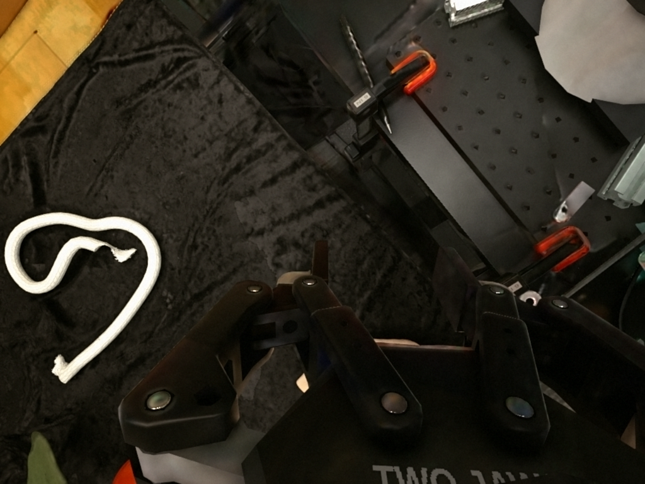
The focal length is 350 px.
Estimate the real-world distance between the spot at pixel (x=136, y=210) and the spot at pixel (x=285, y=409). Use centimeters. 29.8
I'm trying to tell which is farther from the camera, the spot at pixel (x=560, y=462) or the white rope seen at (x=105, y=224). white rope seen at (x=105, y=224)
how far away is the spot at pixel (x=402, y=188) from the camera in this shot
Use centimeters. 117.8
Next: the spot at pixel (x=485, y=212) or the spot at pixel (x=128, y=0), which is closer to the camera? spot at pixel (x=485, y=212)
